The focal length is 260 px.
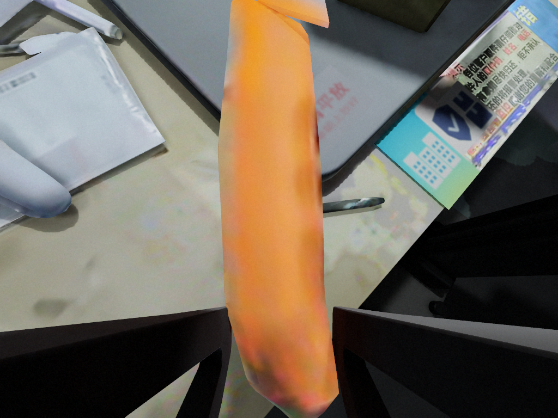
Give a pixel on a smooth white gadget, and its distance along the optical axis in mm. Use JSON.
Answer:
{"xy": [36, 184], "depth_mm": 189}

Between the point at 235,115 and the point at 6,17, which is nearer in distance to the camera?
the point at 235,115

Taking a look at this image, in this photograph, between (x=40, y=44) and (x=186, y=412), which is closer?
(x=186, y=412)

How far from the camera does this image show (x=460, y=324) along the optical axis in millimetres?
38

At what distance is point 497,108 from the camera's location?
30.9 centimetres

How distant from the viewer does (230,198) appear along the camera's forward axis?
0.252ft

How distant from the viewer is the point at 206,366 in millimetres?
72

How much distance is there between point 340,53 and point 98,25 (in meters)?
0.23

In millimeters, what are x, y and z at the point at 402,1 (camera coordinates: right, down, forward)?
(122, -204, 260)

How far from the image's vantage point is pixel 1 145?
0.19 metres

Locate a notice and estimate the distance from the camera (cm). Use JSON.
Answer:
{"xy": [483, 119], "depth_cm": 30.1}

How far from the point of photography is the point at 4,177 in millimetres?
181

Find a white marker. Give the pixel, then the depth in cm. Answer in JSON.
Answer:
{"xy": [70, 10], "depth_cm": 24.3}

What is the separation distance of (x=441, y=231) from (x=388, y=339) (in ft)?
2.67

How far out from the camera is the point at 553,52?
35.3 cm

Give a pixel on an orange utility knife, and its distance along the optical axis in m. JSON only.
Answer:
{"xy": [256, 94], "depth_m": 0.076}

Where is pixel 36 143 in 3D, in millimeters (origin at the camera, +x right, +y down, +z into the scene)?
(-189, -51, 206)

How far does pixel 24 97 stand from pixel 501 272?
831mm

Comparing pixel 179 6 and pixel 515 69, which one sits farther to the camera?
pixel 515 69

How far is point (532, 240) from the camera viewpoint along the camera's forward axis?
0.47 metres
